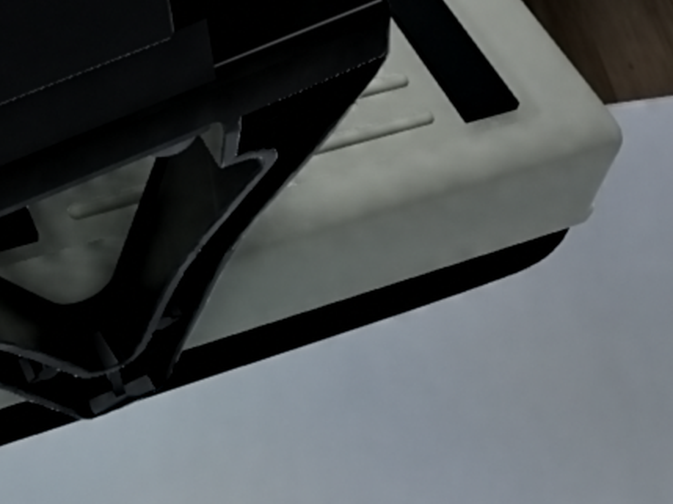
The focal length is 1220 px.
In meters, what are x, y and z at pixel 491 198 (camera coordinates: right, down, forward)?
(0.022, -0.008, 0.177)

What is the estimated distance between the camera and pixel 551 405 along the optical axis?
1.023 feet

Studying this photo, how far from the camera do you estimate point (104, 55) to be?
0.09m

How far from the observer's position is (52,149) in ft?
0.31

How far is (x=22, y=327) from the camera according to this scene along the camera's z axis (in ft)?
0.45

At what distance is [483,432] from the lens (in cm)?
30.7

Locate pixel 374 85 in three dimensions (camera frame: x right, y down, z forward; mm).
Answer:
(5, -24, 176)

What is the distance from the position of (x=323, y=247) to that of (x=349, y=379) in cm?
14.8

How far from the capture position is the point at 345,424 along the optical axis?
0.998 feet

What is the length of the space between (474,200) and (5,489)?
0.16 meters

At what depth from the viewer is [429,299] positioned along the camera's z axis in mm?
192

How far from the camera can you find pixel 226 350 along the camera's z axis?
175 millimetres

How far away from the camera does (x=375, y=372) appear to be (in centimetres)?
31.1

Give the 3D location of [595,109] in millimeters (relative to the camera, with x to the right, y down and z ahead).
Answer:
(37, -21, 182)

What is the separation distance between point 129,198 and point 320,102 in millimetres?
50
